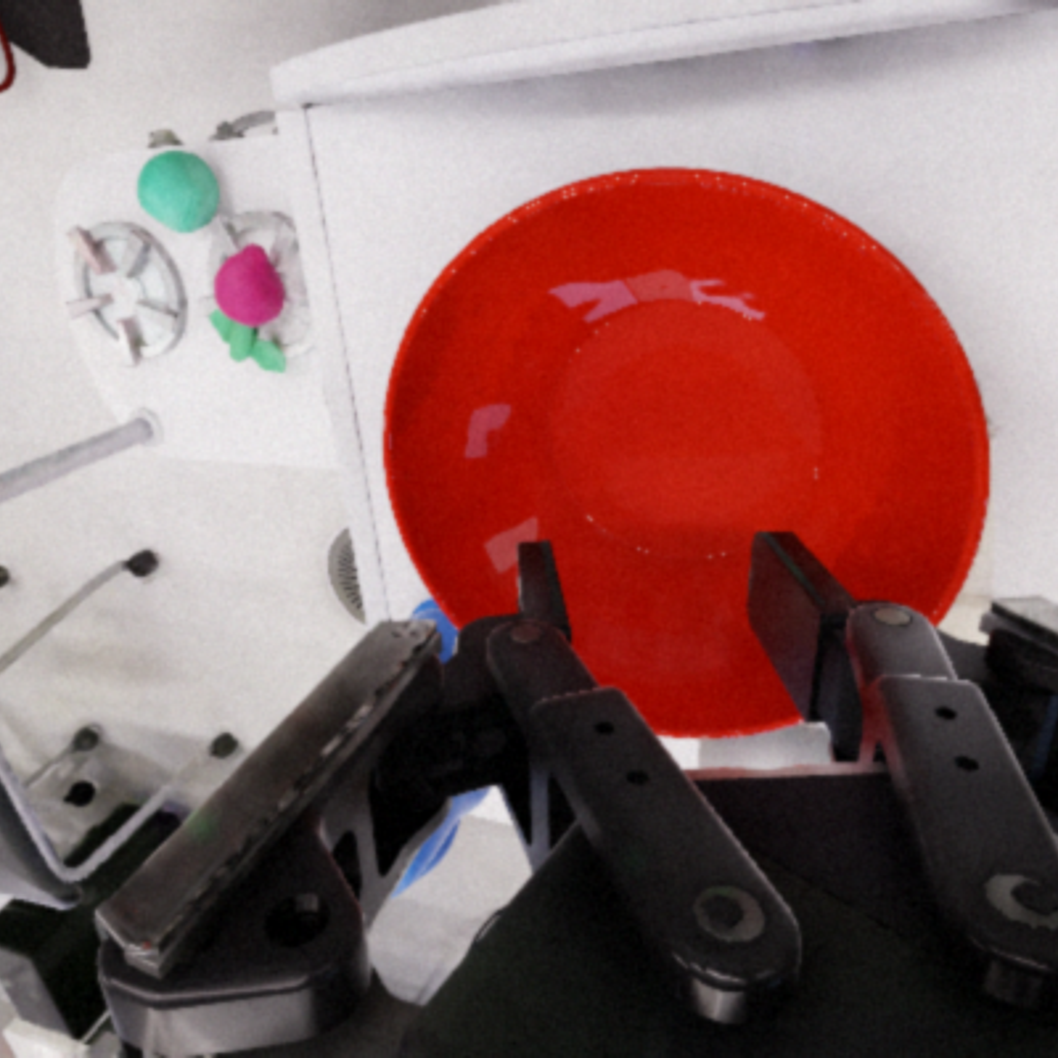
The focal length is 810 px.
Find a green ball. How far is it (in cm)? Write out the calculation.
Position in the image: (186, 194)
Edges: (137, 191), (219, 191)
Size in pixels = 219 - 137 = 82 px
Actual size ≈ 6.6 cm
Depth = focal length · actual size / size in pixels = 810 · 6.6 / 82 = 65.2 cm
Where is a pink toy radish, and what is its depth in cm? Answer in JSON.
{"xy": [244, 308], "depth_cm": 68.9}
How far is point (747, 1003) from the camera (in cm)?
6.4
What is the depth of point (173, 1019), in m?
0.07
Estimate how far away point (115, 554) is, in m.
1.68
